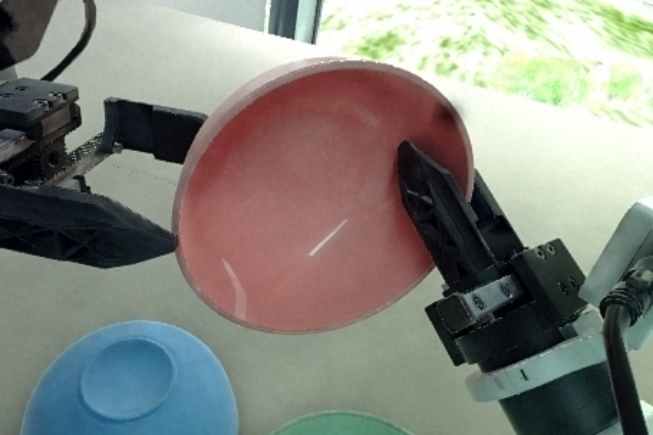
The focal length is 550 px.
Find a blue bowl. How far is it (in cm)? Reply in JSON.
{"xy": [119, 425], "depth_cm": 29.7}
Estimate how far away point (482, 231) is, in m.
0.261
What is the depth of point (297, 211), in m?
0.288
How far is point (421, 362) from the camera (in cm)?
42.2
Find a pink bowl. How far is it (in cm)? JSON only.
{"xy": [271, 210], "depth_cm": 28.3}
